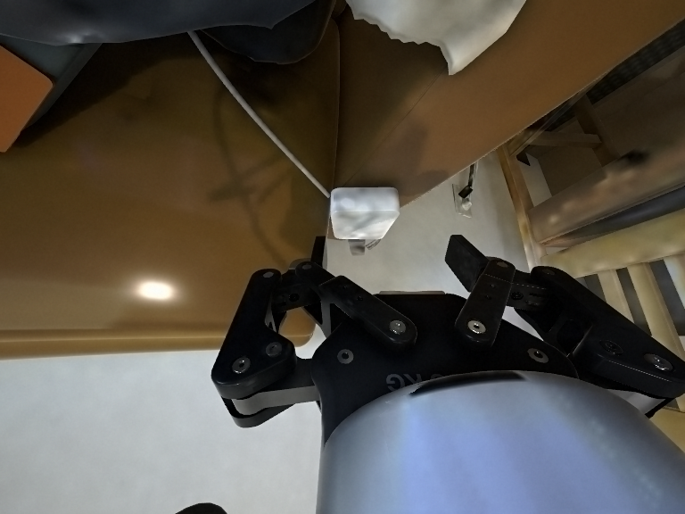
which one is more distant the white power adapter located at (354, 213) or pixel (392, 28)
white power adapter located at (354, 213)
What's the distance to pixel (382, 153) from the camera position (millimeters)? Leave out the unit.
195
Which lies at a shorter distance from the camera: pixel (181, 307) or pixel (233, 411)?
pixel (233, 411)
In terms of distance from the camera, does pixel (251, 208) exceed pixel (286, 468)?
no
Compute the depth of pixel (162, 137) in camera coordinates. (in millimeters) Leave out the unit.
168
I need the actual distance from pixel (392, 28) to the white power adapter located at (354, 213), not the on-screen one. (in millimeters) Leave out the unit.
136
